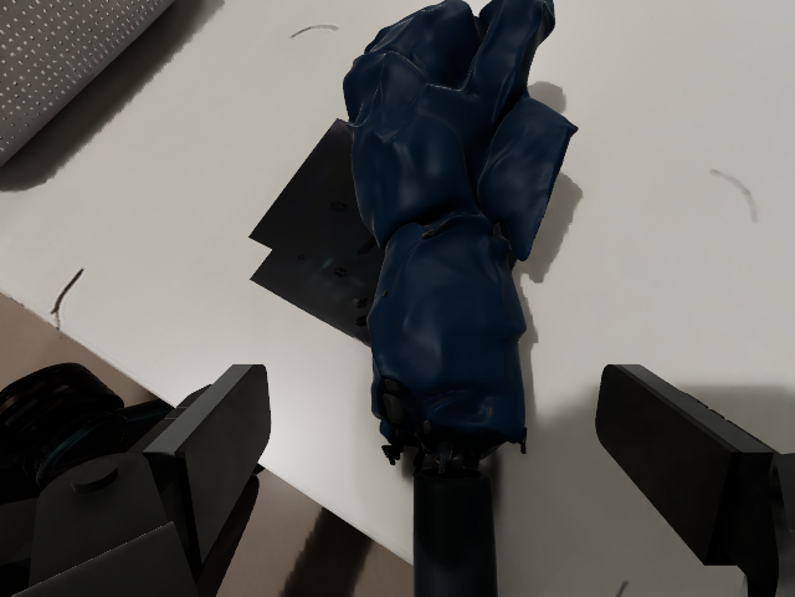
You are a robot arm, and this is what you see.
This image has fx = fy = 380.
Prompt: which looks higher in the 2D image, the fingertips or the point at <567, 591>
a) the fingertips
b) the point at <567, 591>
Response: a

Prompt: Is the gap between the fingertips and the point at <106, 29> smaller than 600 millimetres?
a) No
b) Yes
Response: b

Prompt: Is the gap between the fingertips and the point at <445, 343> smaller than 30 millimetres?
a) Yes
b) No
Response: b

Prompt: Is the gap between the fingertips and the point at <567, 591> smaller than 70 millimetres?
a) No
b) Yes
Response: a

